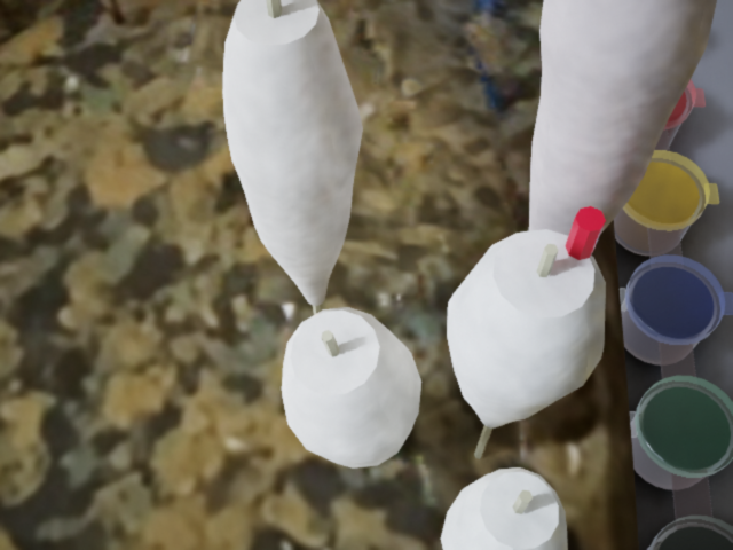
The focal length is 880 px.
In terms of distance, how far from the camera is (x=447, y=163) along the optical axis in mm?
195

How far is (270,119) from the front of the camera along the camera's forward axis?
0.10 meters

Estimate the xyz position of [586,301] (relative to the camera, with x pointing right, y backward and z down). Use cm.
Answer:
(2.5, -10.1, 0.3)

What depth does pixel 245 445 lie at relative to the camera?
6.47 inches

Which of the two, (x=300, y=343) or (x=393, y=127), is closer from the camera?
(x=300, y=343)

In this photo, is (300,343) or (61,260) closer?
(300,343)

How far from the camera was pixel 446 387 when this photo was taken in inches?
6.64

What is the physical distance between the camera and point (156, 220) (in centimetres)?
19.0

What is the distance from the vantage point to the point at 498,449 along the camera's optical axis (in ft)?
0.53

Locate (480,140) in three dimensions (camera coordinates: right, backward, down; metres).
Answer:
(0.026, -0.198, -0.030)

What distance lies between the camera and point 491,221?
187 millimetres

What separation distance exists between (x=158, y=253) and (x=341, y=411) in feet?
0.28

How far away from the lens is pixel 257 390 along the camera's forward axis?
0.557ft

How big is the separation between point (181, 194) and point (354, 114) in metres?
0.09

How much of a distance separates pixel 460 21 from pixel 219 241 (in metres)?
0.08

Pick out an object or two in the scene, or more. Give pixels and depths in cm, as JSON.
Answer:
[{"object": "white foam float", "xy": [377, 408], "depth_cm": 11.7}]

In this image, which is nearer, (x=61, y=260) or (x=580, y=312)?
(x=580, y=312)

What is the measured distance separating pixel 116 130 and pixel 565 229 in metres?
0.12
